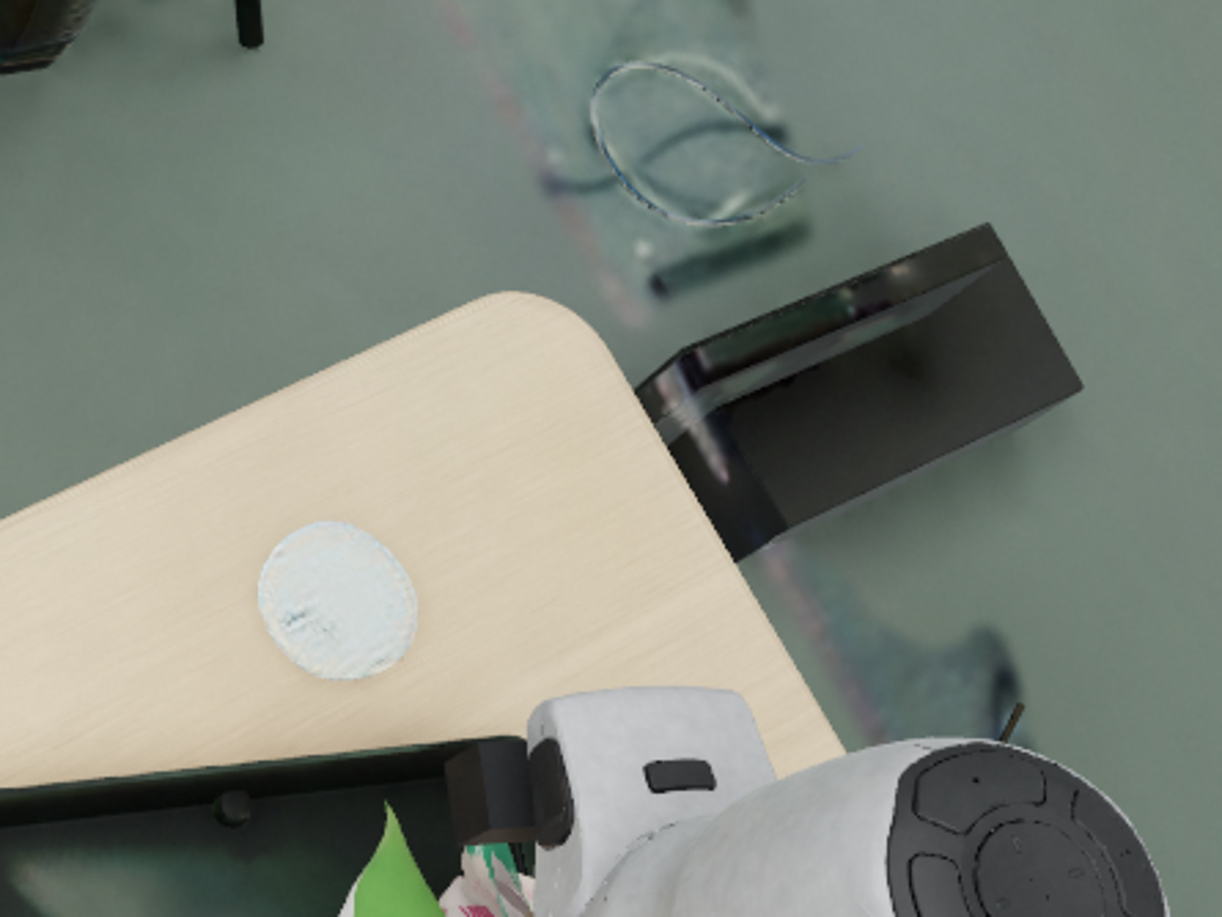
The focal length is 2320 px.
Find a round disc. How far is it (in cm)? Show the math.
Location: (317, 586)
Opposite edges: (277, 544), (395, 661)
Apparent span = √((395 − 277)² + (661 − 544)²) = 166 px
Real span ≈ 7.6 cm
Distance from the camera = focal length × real span ÷ apparent span = 2320 × 7.6 ÷ 166 = 106.2 cm
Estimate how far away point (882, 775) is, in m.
0.512
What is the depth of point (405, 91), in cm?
200.7
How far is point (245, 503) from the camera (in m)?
1.059
